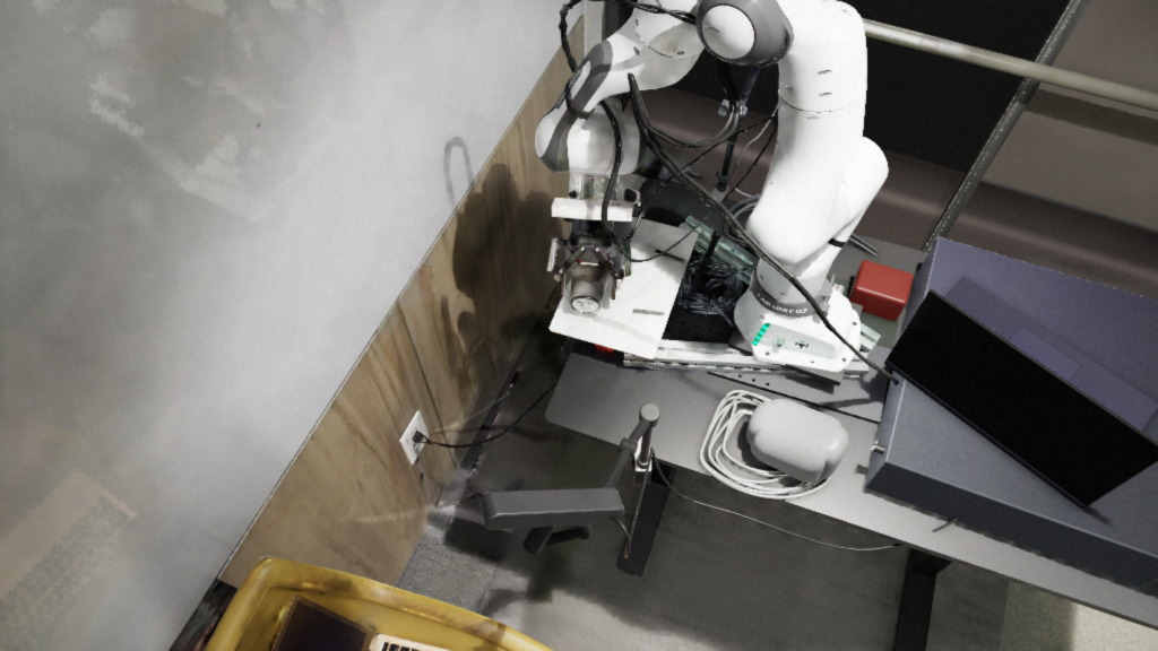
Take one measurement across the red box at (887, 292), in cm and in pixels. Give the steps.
Real span ≈ 10.0 cm
Opposite edges: (852, 282), (907, 299)
Span in the image = sqrt((907 - 852)^2 + (299 - 282)^2) = 58 px
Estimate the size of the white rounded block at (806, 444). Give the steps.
Real span ≈ 15.9 cm
Opposite edges: (750, 416), (840, 461)
Span in the image = sqrt((840 - 750)^2 + (461 - 416)^2) = 101 px
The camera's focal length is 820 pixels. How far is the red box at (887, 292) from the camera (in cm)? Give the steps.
Depth = focal length * real span / span in the image = 820 * 10.0 / 58 = 141.4 cm
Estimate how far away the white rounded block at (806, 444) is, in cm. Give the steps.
Depth = focal length * real span / span in the image = 820 * 15.9 / 101 = 129.1 cm
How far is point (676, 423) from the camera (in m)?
1.453
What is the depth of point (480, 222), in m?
1.862
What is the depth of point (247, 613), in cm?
119.2
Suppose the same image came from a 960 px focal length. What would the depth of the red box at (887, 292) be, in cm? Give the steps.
Depth = focal length * real span / span in the image = 960 * 10.0 / 58 = 165.5 cm
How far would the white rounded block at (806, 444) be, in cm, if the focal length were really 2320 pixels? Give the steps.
Depth = focal length * real span / span in the image = 2320 * 15.9 / 101 = 365.2 cm
